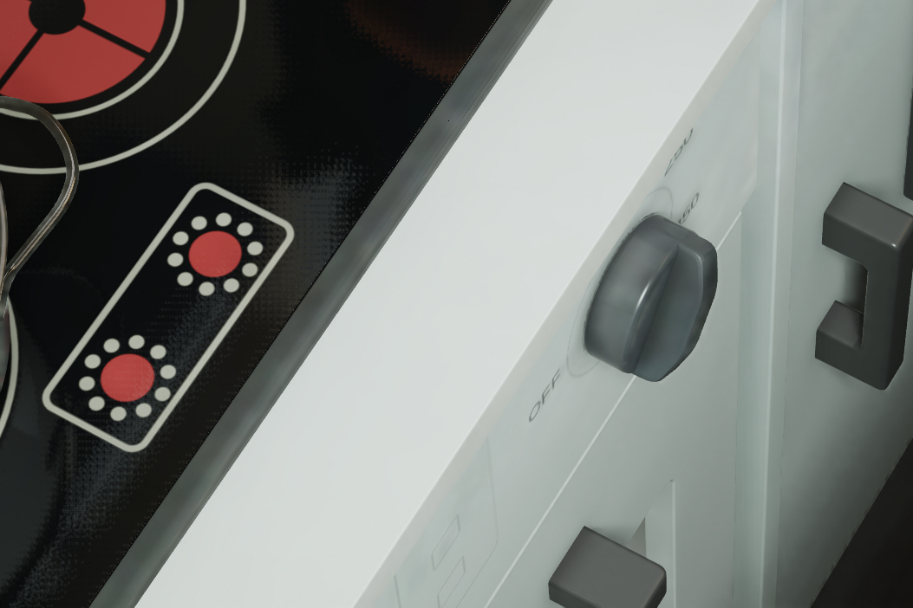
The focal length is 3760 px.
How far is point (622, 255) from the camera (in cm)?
92.2
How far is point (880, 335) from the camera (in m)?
1.147
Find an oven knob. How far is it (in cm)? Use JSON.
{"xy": [662, 293], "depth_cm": 92.9}
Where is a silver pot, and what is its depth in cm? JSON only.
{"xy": [71, 155], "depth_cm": 83.5}
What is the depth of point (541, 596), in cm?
101.4
